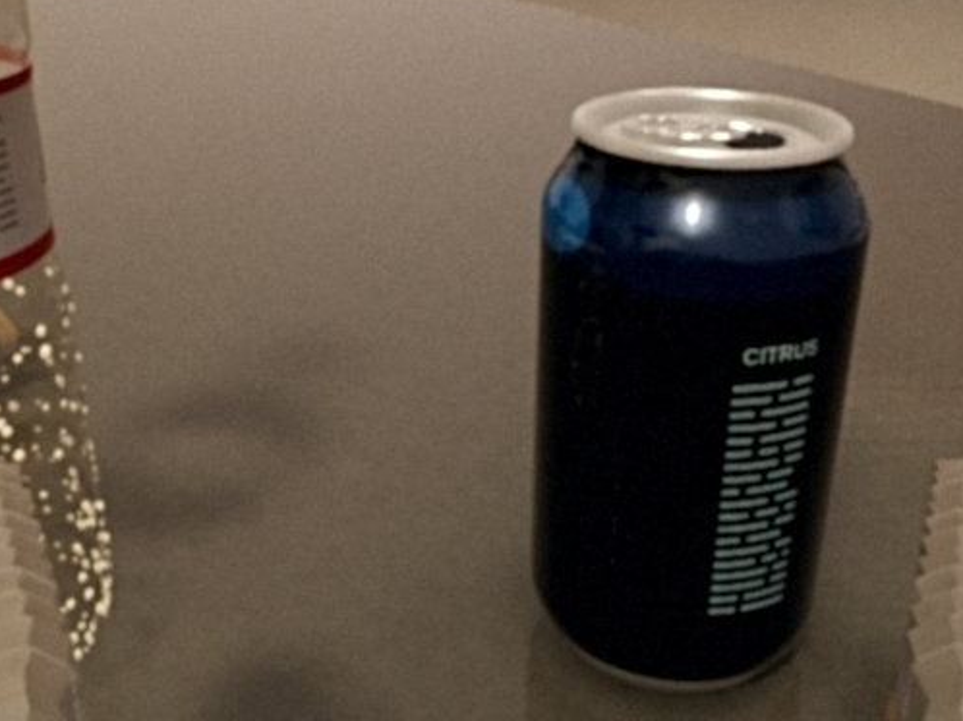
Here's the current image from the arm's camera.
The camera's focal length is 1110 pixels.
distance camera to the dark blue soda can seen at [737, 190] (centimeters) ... 19.9
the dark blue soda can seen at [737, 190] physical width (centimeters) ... 6.2
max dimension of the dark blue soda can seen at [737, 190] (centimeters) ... 13.0
